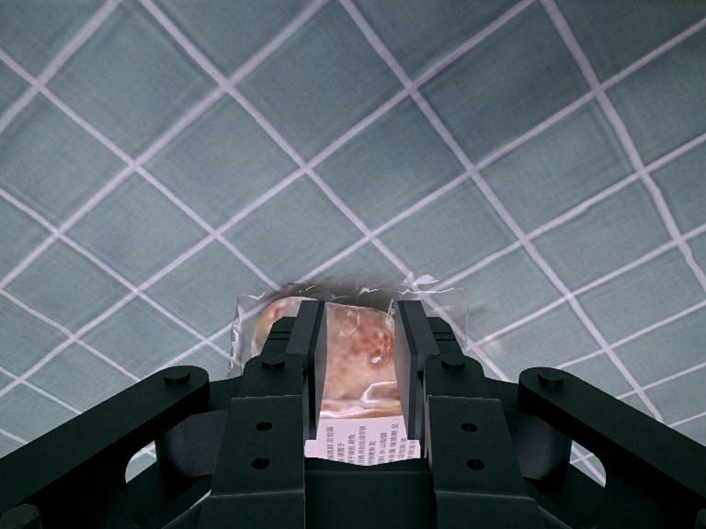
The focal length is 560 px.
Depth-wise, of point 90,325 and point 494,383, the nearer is point 494,383.
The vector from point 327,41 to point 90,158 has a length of 9.4cm.
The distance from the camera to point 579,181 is 20.3cm.
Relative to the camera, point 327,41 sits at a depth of 17.3cm.
